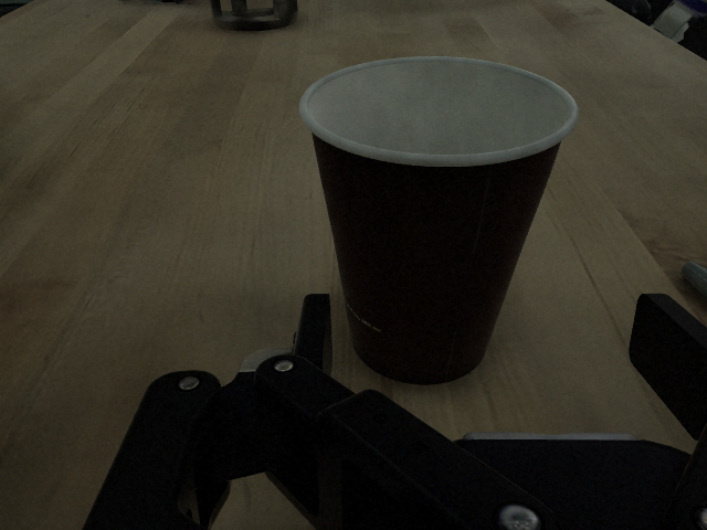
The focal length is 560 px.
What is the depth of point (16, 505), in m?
0.187
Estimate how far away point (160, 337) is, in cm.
25.0
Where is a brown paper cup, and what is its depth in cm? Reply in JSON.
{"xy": [451, 197], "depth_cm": 16.0}
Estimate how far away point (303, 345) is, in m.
0.128
